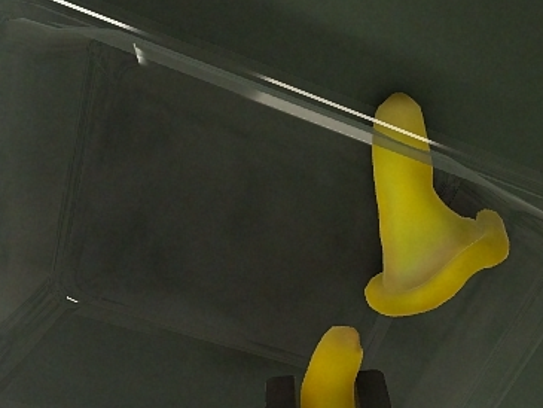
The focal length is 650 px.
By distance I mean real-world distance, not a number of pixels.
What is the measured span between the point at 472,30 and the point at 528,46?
17 mm

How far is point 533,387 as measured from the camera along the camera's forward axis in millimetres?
241

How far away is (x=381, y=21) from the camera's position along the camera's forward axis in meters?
0.174

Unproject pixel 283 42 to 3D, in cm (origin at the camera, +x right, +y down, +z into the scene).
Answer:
(0.3, -4.3, 17.6)

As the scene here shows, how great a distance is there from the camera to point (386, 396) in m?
0.161

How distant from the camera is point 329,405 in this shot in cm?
16.2

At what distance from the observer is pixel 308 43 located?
0.578 ft

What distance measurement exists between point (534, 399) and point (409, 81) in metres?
0.140

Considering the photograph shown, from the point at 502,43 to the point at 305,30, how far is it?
54mm

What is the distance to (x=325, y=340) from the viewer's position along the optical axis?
160mm

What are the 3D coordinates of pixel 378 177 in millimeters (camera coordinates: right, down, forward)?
(31, -7, 186)

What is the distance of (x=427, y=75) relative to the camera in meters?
0.181

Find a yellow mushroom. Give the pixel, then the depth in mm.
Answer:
(441, 253), 180 mm

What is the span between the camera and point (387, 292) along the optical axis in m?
0.195
